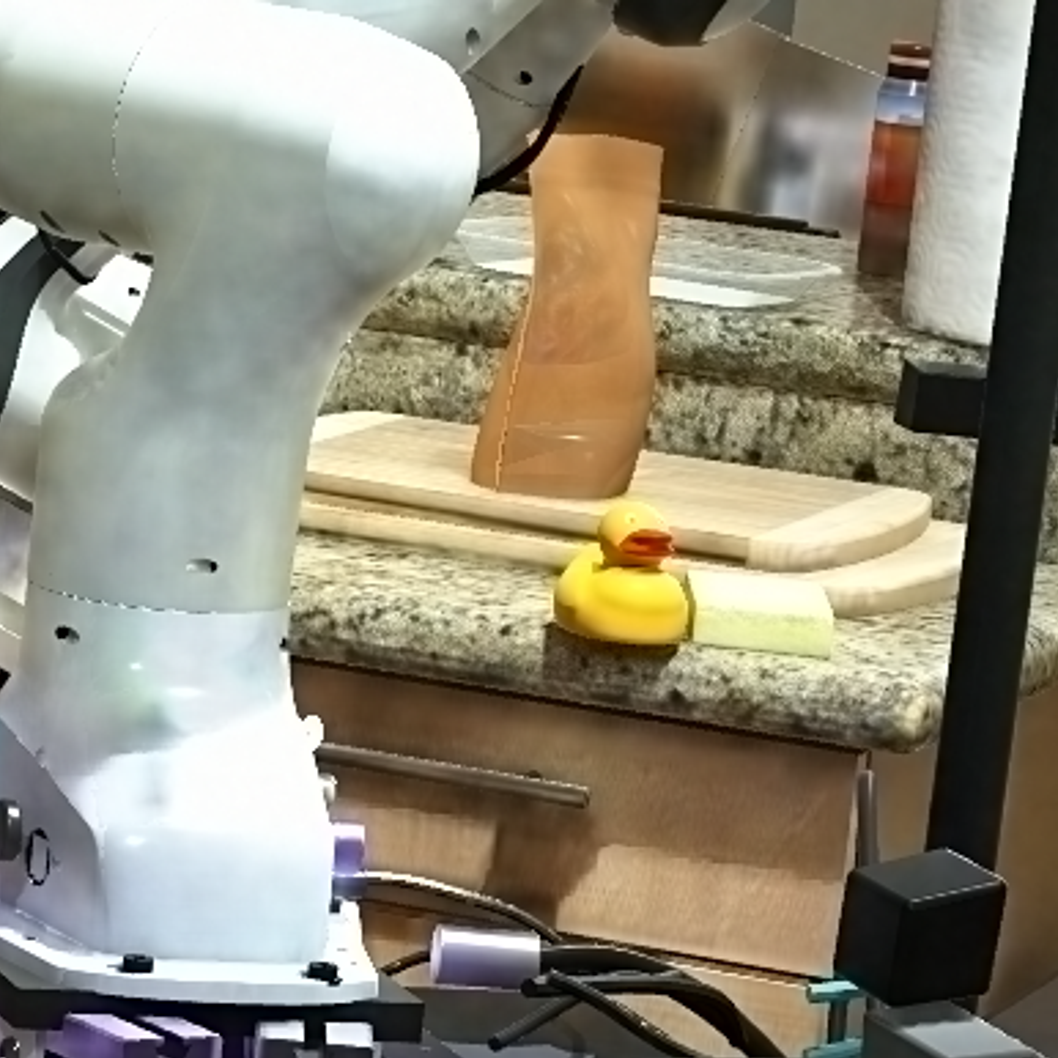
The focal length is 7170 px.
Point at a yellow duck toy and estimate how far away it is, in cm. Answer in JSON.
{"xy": [609, 587], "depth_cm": 352.5}
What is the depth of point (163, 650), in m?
2.923
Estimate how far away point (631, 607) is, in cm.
352.1
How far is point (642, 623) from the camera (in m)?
3.524
